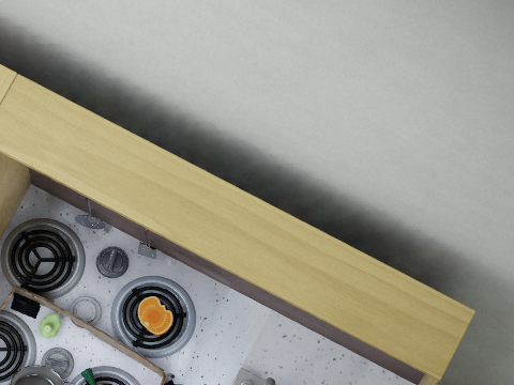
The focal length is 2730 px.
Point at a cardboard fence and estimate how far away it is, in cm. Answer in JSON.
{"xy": [115, 341], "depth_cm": 441.4}
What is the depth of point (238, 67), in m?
3.580
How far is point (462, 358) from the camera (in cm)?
451.1
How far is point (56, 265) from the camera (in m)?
4.462
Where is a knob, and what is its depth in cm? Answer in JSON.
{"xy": [108, 267], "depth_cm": 446.2}
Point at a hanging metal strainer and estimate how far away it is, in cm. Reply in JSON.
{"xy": [91, 225], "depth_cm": 445.9}
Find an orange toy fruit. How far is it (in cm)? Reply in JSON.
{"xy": [154, 324], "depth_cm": 442.2}
